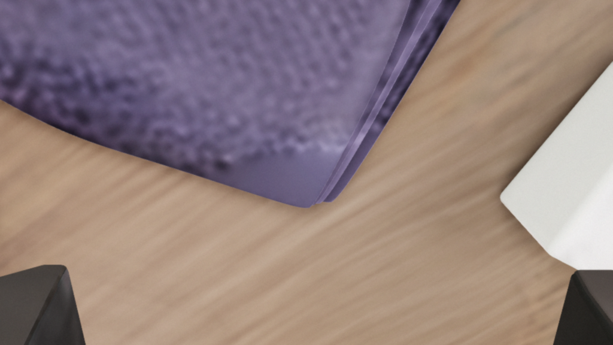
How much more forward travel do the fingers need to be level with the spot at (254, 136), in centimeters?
approx. 8.8 centimeters
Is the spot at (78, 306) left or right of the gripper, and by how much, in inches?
left by 2.6 inches
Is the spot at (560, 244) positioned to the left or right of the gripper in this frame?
right
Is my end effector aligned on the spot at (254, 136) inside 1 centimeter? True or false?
false
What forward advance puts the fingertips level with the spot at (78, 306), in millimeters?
approx. 86 millimeters
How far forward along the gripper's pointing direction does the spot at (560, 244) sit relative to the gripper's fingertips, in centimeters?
approx. 6.8 centimeters
